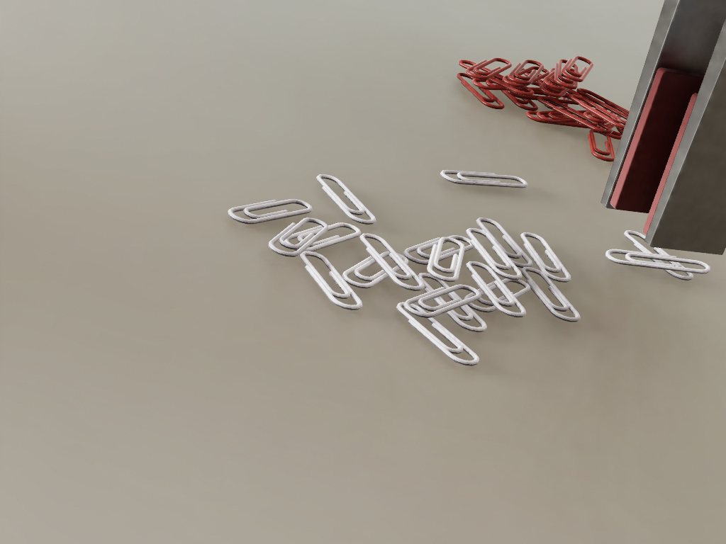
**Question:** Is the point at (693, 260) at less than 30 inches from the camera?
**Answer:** yes

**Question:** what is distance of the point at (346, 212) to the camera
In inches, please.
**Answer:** 21.7 inches

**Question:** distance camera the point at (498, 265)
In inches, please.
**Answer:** 21.3 inches

